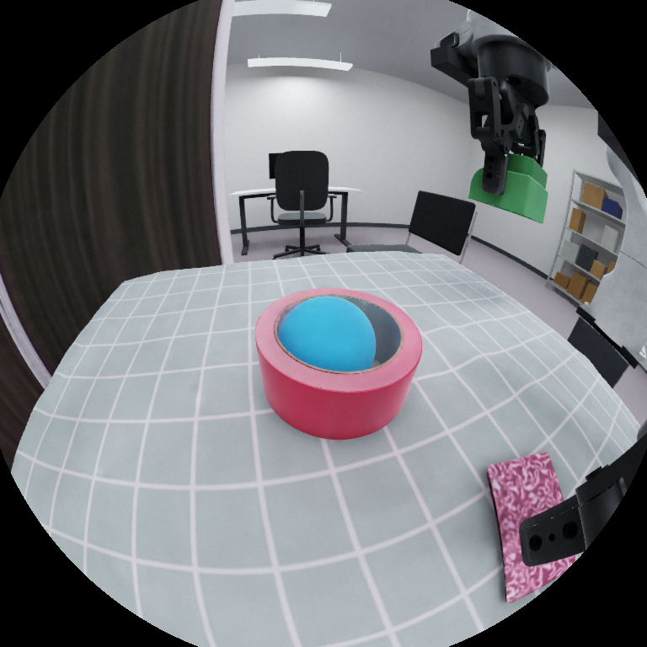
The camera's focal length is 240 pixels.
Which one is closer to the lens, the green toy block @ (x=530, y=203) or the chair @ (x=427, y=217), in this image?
The green toy block.
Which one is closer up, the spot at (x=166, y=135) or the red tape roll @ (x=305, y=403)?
The red tape roll @ (x=305, y=403).
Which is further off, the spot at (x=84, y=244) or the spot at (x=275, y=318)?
The spot at (x=84, y=244).
